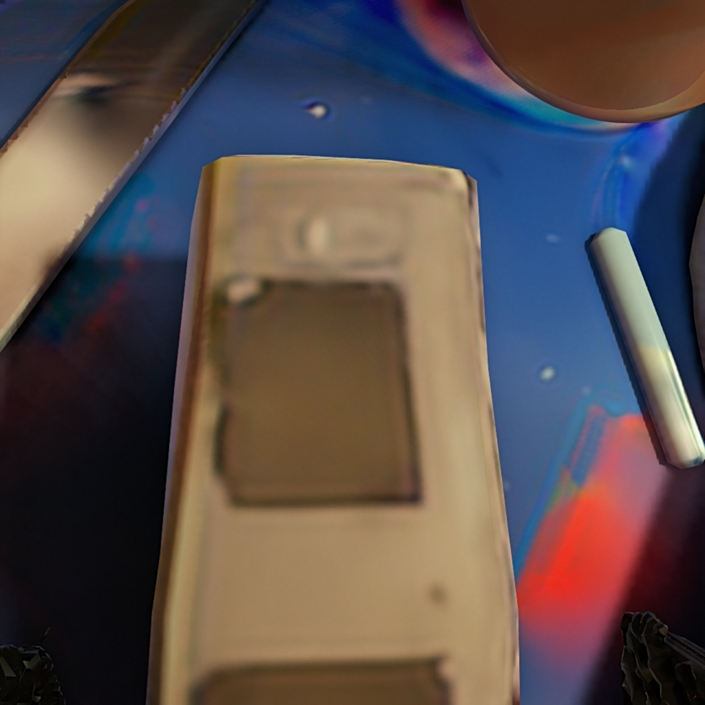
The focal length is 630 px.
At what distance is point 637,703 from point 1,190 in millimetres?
159

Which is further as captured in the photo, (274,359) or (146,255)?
(146,255)

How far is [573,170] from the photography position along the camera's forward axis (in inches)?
6.91

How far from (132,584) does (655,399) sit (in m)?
0.132

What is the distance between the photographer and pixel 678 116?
0.600 feet

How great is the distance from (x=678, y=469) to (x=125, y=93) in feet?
0.545

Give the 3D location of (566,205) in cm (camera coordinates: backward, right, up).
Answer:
(-17.3, 5.9, 4.0)

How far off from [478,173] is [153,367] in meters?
0.100

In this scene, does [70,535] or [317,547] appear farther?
[70,535]

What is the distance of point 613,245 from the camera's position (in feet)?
0.540

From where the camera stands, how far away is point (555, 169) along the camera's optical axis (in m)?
0.175

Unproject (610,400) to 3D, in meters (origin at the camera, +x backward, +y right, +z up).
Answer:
(-0.161, 0.066, -0.012)

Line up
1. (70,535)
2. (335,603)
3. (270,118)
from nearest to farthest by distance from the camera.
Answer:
(335,603) < (70,535) < (270,118)

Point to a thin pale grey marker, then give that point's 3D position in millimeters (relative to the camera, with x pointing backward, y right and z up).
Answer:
(679, 436), at (-154, 80, -20)

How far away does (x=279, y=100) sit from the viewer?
0.562 feet

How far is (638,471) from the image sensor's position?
0.157 m

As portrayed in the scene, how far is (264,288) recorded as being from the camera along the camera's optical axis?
0.096 meters

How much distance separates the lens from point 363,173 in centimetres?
10.2
